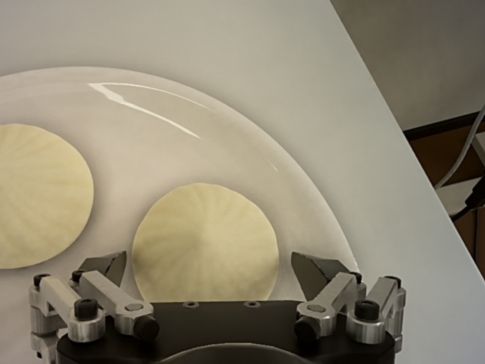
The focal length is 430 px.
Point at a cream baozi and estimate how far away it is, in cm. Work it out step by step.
Pixel: (12, 199)
Edge pixels: (15, 123), (15, 267)
Apparent size = 267 - 123 = 144 px
Real size ~ 7.7 cm
Depth = focal length * real size / apparent size = 430 * 7.7 / 144 = 23.0 cm
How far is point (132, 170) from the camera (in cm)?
26.5
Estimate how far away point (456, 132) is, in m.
1.148
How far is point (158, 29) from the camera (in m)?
0.317
